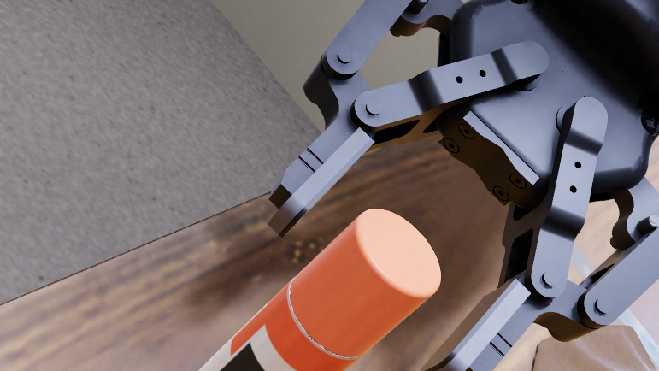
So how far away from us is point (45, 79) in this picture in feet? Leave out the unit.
5.9
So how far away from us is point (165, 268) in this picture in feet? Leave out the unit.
1.2
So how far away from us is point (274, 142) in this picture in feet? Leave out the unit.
6.8
